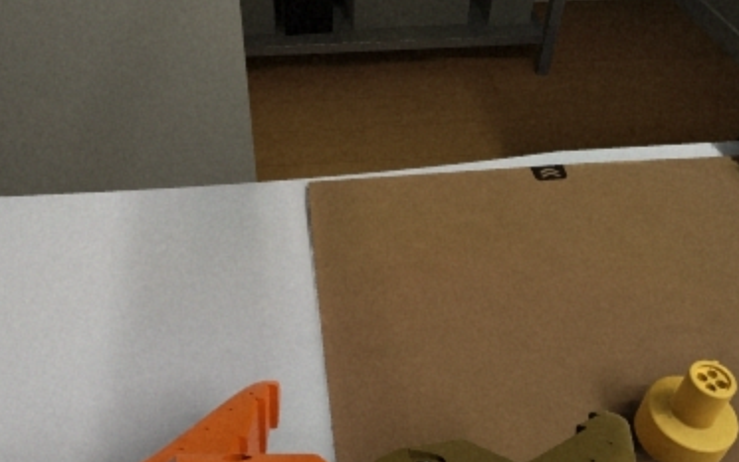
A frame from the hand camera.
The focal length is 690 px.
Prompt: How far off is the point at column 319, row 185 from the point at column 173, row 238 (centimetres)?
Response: About 6.5 cm.

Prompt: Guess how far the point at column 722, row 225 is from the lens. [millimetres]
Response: About 286 mm.

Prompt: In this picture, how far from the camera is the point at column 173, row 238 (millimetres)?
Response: About 272 mm.

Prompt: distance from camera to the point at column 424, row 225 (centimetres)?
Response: About 27.9 cm.

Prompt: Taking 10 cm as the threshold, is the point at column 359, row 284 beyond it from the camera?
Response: Yes.

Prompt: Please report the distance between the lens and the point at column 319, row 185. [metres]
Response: About 0.292 m.

